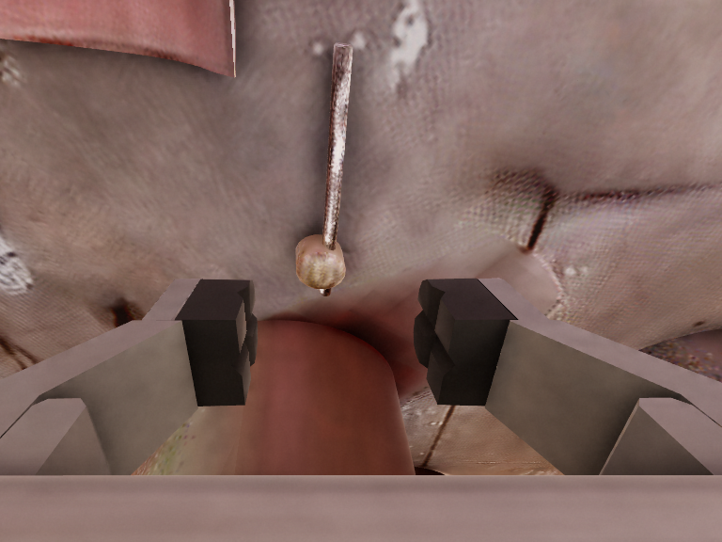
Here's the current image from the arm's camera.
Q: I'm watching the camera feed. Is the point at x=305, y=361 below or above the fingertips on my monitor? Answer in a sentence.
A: In the shot, the point at x=305, y=361 is below the fingertips.
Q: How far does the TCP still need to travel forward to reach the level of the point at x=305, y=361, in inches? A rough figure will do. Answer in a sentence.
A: The forward offset of the point at x=305, y=361 from the gripper's fingertips along the gripper's pointing direction is 2 inches.
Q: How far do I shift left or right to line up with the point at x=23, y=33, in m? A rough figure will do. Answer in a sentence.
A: The lateral offset of the point at x=23, y=33 from the gripper fingertips is 0.07 metres to the left.
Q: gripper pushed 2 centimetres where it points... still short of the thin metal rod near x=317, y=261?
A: Yes
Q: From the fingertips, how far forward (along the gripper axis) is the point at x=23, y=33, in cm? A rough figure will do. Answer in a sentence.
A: The approach depth from the fingertips to the point at x=23, y=33 is about 3 centimetres.
